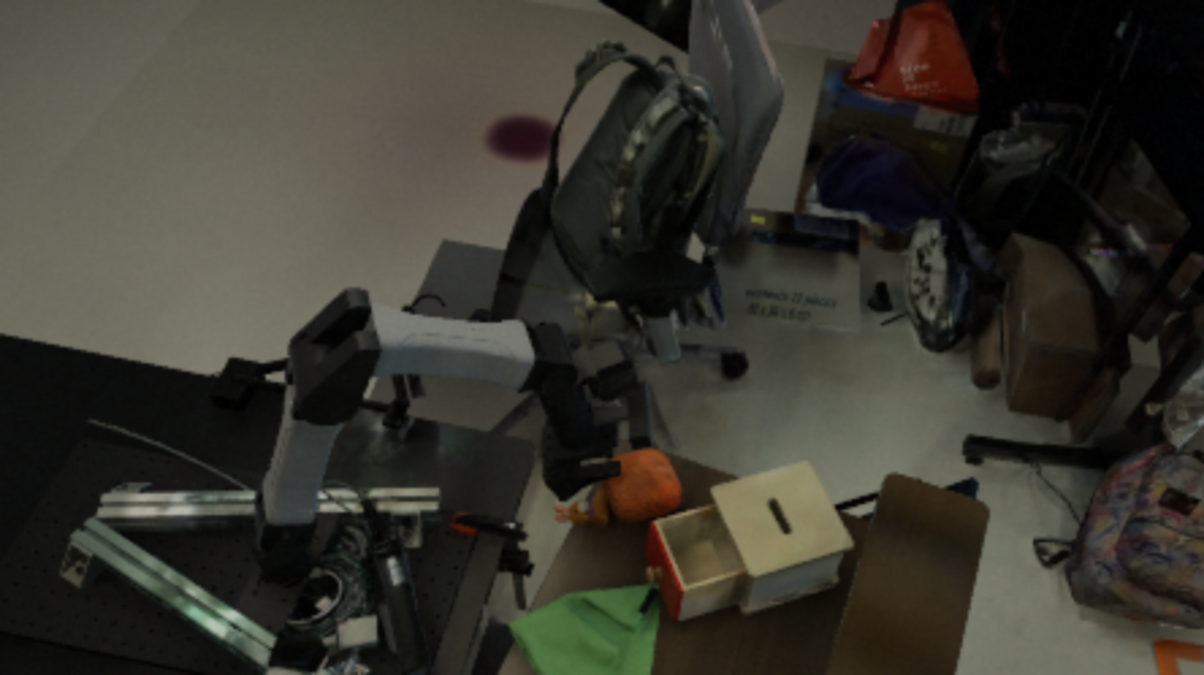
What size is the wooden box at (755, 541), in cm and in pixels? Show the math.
Physical size: about 27.2 cm
Endpoints: (645, 576), (837, 516)
Size in the image = sqrt((837 - 645)^2 + (576 - 516)^2) = 201 px
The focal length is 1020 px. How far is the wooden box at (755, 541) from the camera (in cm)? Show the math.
Depth = focal length * physical size / size in the image = 1020 * 27.2 / 201 = 138.0 cm
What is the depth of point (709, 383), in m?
2.594
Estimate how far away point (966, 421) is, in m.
2.572
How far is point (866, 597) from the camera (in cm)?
129.2
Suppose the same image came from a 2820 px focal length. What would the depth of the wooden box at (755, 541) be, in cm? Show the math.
Depth = focal length * physical size / size in the image = 2820 * 27.2 / 201 = 381.6 cm
